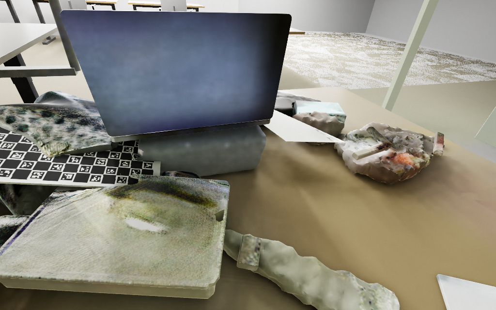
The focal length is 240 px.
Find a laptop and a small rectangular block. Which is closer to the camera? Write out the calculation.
Laptop: pixel (233, 64), depth ≈ 44.2 cm
Small rectangular block: pixel (248, 247), depth ≈ 35.9 cm
Depths: 35.9 < 44.2
Closer to the camera: small rectangular block
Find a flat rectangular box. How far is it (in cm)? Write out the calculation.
Location: (138, 250)
Edge pixels: (19, 227), (223, 239)
Size in the image = √((223 - 19)² + (239 - 227)²) = 204 px
True size ≈ 28.7 cm
Distance from the camera = focal length · true size / size in the image = 240 · 28.7 / 204 = 33.8 cm
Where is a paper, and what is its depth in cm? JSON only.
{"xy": [279, 122], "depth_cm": 65.8}
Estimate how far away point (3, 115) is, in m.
0.46
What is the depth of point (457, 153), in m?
0.76
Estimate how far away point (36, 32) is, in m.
1.36
